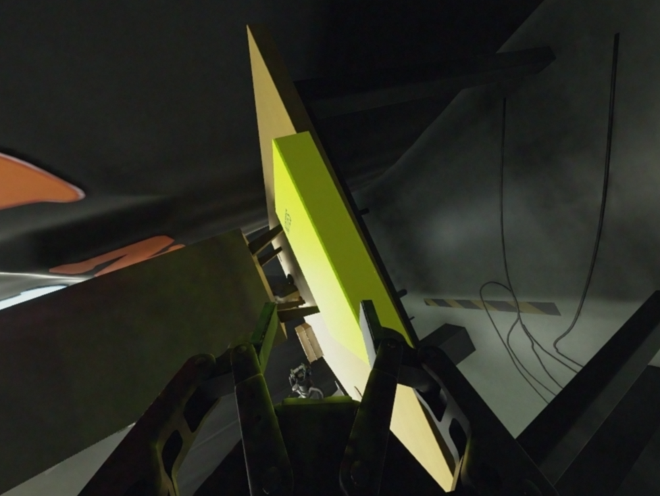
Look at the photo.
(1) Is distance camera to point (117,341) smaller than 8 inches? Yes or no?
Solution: No
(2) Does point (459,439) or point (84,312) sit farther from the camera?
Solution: point (84,312)
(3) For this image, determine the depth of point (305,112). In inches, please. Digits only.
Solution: 10.0
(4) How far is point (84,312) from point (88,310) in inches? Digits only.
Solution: 0.3
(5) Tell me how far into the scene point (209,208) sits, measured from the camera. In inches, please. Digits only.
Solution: 28.5
